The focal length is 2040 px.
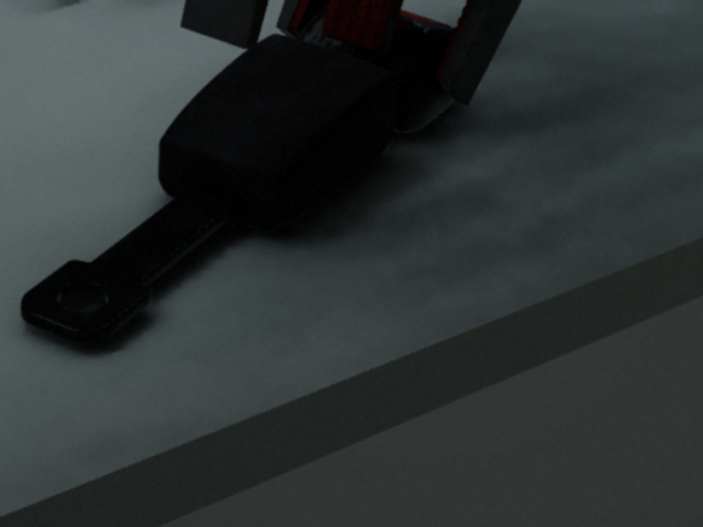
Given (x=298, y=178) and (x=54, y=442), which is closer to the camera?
(x=54, y=442)

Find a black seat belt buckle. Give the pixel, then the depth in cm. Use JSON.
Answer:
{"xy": [292, 152], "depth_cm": 62.3}

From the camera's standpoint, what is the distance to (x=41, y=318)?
567 millimetres

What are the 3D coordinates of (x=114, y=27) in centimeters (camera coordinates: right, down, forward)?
(-8.7, -8.6, 74.6)

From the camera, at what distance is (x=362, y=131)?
25.60 inches

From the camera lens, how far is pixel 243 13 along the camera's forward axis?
23.23 inches

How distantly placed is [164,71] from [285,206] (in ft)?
0.385

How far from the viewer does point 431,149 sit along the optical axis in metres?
0.689

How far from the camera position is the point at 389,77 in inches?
26.02

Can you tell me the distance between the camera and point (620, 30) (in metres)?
0.787

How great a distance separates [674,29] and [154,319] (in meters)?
0.297

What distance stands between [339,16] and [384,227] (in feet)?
0.267

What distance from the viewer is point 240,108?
63.7 cm

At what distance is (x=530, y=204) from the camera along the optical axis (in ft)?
2.175

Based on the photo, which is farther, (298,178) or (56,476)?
(298,178)

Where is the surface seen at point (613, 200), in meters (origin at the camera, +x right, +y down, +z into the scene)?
(0.086, -0.021, 0.671)

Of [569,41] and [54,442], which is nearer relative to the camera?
[54,442]

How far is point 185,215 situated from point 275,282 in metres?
0.035
